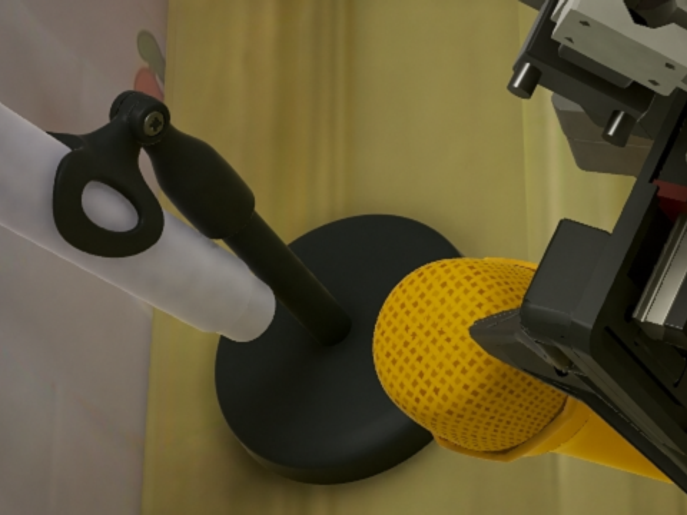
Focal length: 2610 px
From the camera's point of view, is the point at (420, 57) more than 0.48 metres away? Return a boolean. True
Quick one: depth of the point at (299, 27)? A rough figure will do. About 1.14 metres
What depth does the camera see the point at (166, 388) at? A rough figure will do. About 1.06 metres
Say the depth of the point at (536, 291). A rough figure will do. About 0.45 metres
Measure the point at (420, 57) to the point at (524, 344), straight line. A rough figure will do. About 0.59 metres
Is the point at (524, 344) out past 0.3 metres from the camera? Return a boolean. True
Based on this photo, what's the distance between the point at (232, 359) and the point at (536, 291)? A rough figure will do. About 0.59 metres
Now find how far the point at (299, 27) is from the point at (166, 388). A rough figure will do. About 0.18 metres
